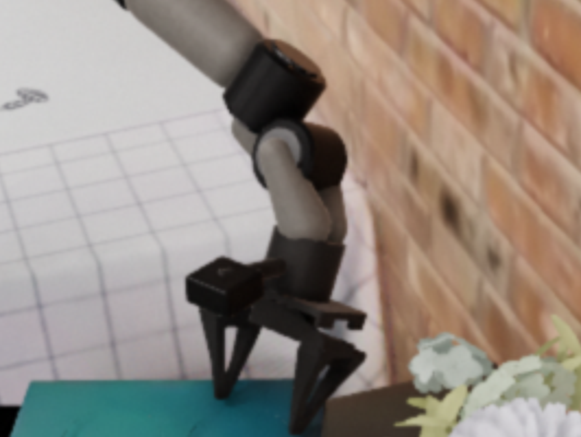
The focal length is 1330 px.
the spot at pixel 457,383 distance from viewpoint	70.9 cm
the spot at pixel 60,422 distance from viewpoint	103.4 cm
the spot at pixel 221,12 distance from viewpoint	104.5 cm
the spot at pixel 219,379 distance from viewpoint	103.3 cm
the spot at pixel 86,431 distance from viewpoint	102.5 cm
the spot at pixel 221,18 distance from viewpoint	104.1 cm
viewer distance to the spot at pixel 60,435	102.0 cm
